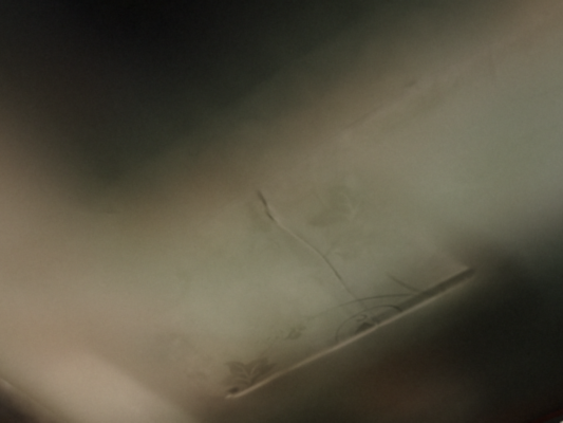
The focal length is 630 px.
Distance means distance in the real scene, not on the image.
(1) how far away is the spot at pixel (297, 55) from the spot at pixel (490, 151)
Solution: 11 inches
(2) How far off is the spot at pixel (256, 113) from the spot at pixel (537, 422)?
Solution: 32 inches
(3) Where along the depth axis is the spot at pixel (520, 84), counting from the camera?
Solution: 31 inches
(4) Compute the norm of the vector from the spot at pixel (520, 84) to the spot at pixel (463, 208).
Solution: 7 inches
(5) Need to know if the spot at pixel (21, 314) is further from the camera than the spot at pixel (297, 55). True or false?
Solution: true
